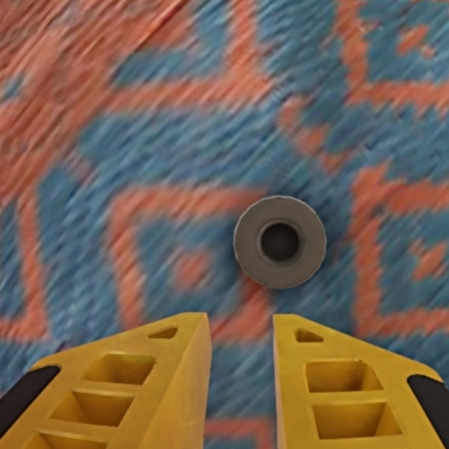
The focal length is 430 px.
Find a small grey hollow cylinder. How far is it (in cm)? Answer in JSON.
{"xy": [283, 256], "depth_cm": 11.6}
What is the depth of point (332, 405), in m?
0.058
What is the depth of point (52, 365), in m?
0.064
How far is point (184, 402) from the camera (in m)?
0.071
